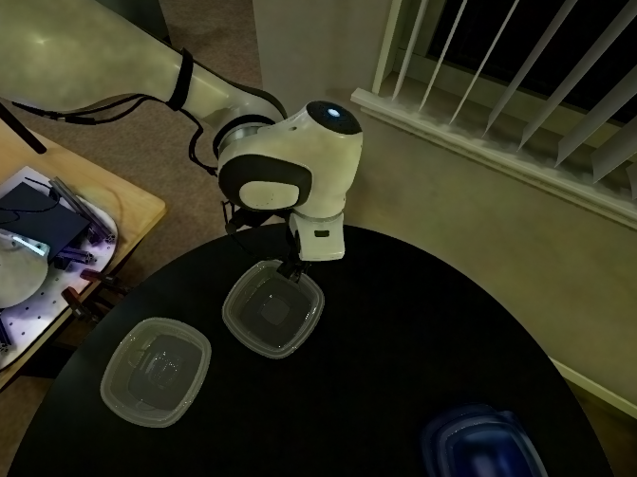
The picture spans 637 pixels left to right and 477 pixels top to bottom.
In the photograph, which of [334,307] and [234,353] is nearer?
[234,353]

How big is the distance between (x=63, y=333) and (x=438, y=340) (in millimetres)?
1576

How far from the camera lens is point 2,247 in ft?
1.857

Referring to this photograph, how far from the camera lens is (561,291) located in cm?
99.1

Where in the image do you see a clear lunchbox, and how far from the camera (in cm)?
(157, 387), 56.0 cm

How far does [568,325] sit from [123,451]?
4.419ft

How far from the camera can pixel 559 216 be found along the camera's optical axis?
801 millimetres

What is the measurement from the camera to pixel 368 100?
2.630 ft

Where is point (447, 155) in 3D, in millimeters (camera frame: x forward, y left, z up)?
(839, -345, 223)

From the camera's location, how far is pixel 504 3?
0.655 metres

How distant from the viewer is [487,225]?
947 mm

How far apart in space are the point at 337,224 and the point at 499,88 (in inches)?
24.52

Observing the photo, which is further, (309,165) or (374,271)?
(374,271)

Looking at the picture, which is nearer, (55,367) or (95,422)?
(95,422)

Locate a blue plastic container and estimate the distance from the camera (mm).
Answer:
[447,415], 561 mm

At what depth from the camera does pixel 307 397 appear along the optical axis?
577 millimetres

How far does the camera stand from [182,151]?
1.846 metres

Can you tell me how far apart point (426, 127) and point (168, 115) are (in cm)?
186.2

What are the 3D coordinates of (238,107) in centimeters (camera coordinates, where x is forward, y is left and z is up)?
(38.6, 10.4, 17.0)
